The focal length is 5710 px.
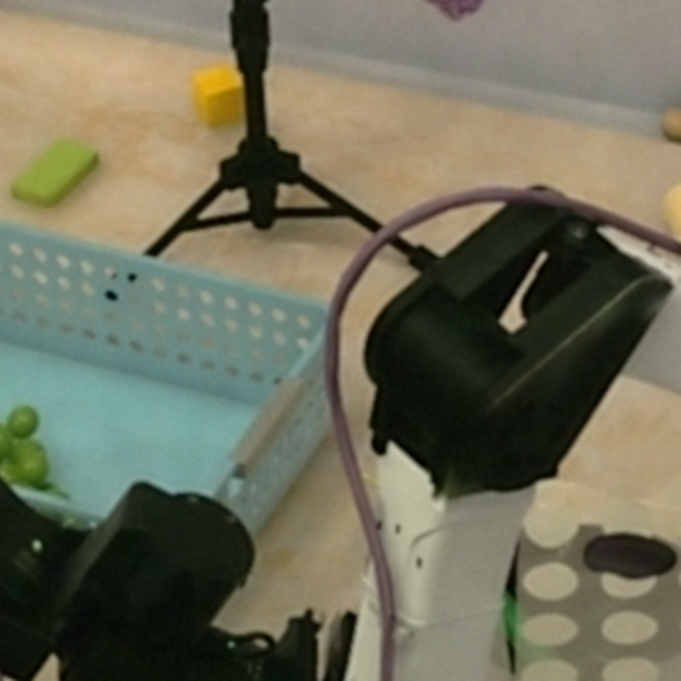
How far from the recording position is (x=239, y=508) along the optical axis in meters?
3.172

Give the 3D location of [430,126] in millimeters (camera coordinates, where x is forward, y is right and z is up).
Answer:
(3444, 54, 129)

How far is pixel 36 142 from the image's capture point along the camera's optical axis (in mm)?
3454

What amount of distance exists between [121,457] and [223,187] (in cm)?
19.9

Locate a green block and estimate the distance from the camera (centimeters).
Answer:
(44, 187), 339.8 centimeters

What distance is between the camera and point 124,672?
286.9 cm

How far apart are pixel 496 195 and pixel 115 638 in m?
0.365

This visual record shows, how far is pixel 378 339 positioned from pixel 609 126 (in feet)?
2.692

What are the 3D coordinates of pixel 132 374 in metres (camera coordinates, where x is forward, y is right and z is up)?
(3.264, -0.119, -0.020)

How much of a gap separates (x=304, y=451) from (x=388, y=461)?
1.716 ft

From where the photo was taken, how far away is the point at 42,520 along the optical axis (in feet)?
9.489

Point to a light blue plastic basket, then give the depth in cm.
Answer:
(201, 416), 323.6 cm

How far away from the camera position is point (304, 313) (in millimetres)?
3183

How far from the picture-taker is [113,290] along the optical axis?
127.31 inches

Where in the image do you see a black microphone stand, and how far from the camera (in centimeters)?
(247,16), 325.7 centimeters

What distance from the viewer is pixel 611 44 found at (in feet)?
11.286

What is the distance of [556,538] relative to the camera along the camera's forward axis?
119.23 inches

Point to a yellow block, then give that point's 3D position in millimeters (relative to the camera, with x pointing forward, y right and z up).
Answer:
[225, 99], at (3445, -70, 146)
